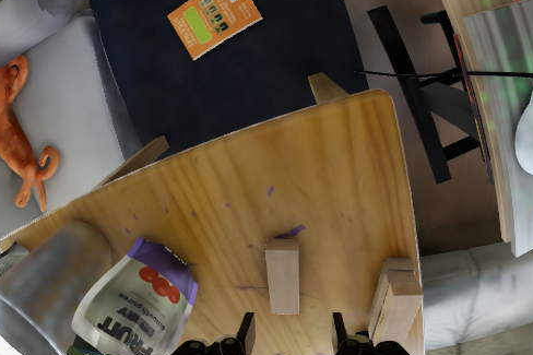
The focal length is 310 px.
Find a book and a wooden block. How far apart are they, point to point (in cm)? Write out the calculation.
Book: at (220, 8), depth ≈ 59.8 cm
Wooden block: at (287, 296), depth ≈ 25.6 cm
Difference across the image ≈ 55.6 cm
Depth difference = 59.8 − 25.6 = 34.2 cm
Straight-line distance = √(difference across the image² + depth difference²) = √(55.6² + 34.2²) = 65.3 cm
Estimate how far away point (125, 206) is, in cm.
23.5
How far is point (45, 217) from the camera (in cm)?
24.4
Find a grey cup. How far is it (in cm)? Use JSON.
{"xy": [55, 285], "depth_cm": 17.5}
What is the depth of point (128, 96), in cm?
70.2
